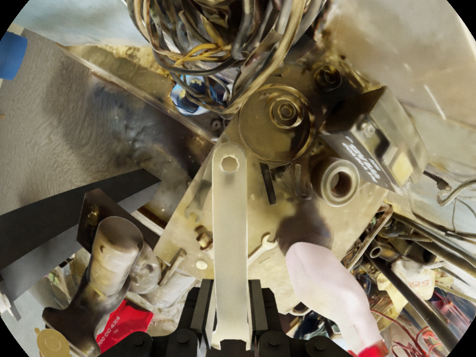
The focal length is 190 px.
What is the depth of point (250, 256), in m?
0.28
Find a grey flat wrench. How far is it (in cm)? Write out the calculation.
Location: (227, 293)
Endpoints: (213, 246), (247, 246)
Apparent size = 247 - 213 = 34 px
True size ~ 1.7 cm
Distance = focal length * true size / apparent size = 190 * 1.7 / 34 = 9.5 cm
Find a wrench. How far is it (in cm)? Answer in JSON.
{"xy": [253, 255], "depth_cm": 27.8}
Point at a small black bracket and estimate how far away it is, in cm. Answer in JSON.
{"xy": [273, 175], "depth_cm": 25.1}
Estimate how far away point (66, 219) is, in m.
0.37
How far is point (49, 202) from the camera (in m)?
0.36
